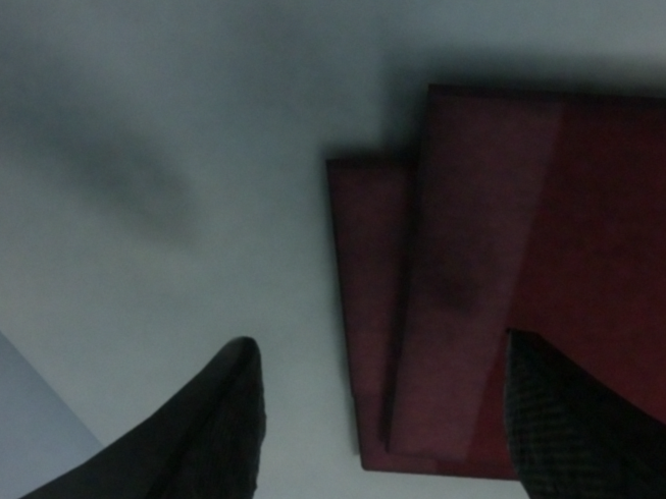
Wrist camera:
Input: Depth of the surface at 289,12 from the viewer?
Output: 3.9 inches
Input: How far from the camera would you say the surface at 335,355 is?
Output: 6.4 inches
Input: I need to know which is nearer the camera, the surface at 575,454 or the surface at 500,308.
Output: The surface at 575,454
